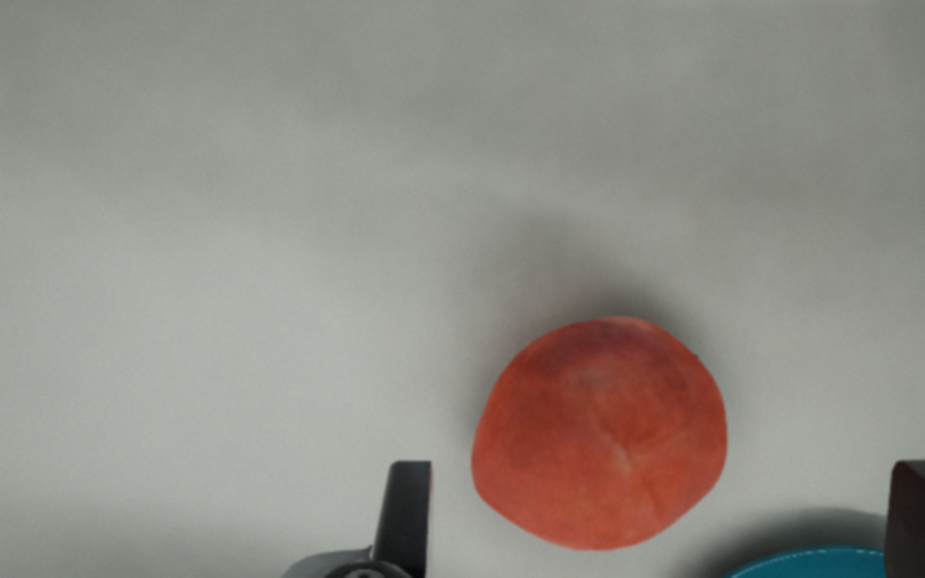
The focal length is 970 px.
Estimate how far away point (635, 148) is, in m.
0.216
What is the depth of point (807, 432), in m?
0.230
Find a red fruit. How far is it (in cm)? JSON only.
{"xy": [614, 399], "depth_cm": 17.0}
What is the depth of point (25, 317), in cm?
21.8
